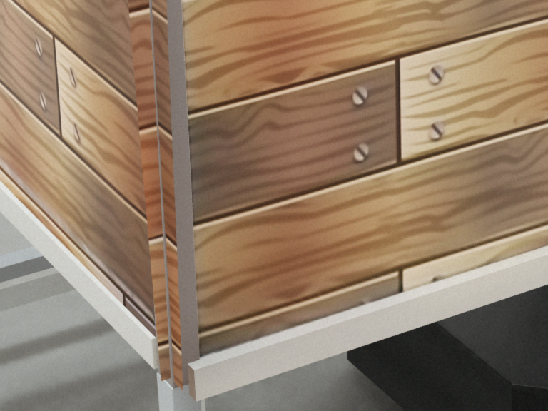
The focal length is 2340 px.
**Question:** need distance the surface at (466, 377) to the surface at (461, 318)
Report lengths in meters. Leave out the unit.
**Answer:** 0.10

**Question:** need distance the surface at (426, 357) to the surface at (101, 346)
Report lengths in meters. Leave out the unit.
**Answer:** 0.67

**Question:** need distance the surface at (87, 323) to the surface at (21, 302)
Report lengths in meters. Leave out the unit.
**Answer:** 0.28

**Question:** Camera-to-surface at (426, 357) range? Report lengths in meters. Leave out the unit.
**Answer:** 3.57

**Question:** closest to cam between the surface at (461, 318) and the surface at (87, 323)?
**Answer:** surface at (461, 318)

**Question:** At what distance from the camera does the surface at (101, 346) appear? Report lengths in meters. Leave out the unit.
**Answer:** 3.98

